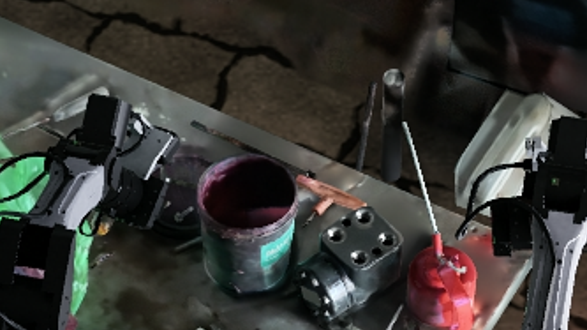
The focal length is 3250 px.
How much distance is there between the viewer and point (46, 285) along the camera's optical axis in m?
3.75

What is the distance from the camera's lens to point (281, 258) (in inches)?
166.41

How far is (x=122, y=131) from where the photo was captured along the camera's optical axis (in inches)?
159.28

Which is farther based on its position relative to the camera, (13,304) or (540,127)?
(540,127)

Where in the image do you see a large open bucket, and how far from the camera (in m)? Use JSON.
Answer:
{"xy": [235, 223], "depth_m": 4.277}

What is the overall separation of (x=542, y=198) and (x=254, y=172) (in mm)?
675

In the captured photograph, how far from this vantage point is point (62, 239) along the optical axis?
3.75m

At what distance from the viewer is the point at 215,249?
420.1 centimetres

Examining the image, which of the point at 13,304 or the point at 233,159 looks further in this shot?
the point at 233,159

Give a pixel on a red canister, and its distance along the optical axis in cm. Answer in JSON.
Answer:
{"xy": [455, 299], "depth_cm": 413.2}

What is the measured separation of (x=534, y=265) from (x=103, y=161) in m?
0.59

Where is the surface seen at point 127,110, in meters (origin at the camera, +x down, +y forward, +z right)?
(-0.068, 4.051, -0.207)

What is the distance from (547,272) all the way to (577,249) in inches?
1.75

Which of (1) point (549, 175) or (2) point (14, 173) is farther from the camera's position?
(2) point (14, 173)

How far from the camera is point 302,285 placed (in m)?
4.22

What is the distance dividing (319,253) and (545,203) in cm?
60.3

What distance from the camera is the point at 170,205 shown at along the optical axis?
14.215 ft

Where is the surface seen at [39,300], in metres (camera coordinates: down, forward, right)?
(0.157, 3.759, -0.293)

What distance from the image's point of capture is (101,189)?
12.920 feet
